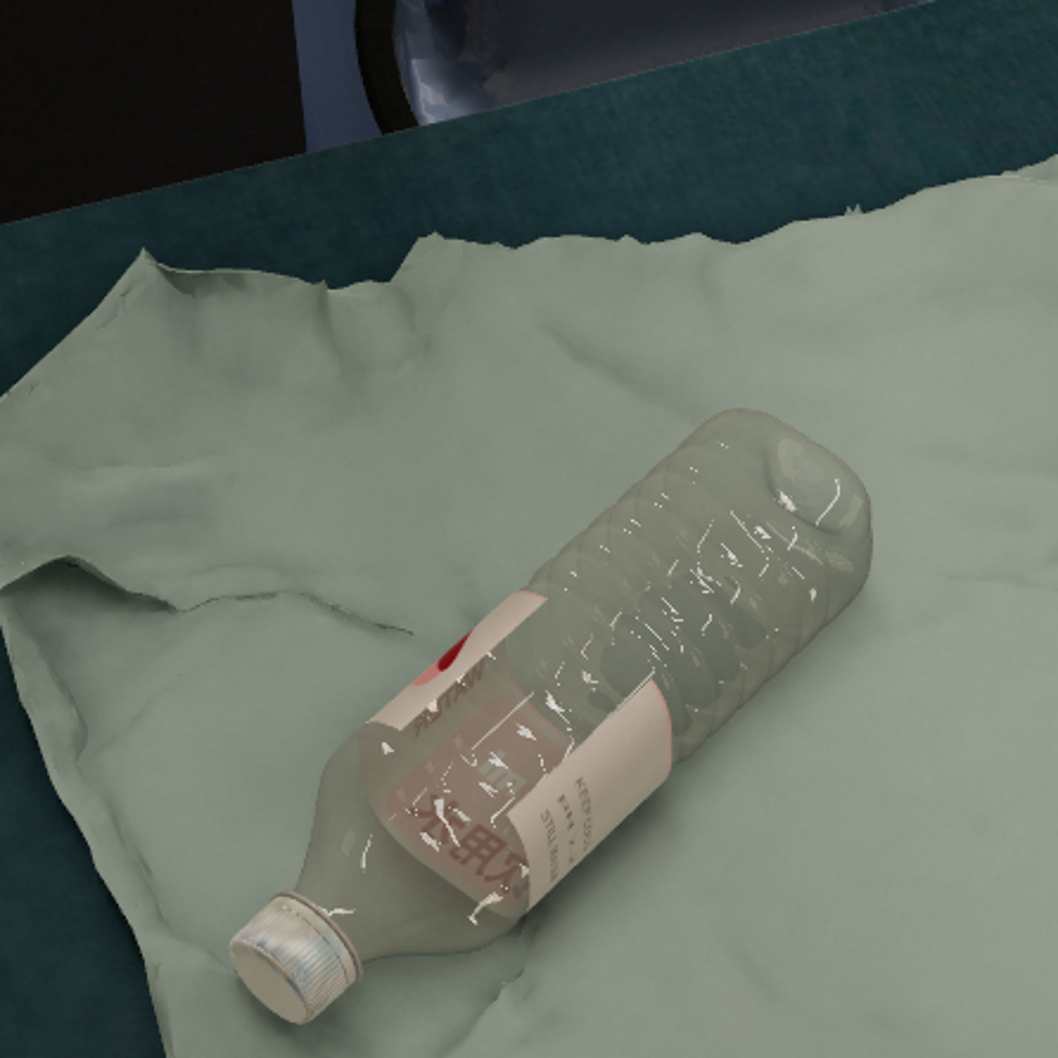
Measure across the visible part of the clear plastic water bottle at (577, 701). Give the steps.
Actual size ≈ 6.8 cm
Edges: (491, 612), (659, 786)
Apparent size = √((659 − 491)² + (786 − 612)²) = 242 px
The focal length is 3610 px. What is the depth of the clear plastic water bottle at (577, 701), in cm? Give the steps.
Depth = focal length × actual size / apparent size = 3610 × 6.8 / 242 = 101.4 cm
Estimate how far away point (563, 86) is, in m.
1.47
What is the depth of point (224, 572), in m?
1.08
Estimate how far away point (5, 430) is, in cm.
108.0
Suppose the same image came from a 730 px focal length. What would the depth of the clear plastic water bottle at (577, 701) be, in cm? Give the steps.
Depth = focal length × actual size / apparent size = 730 × 6.8 / 242 = 20.5 cm
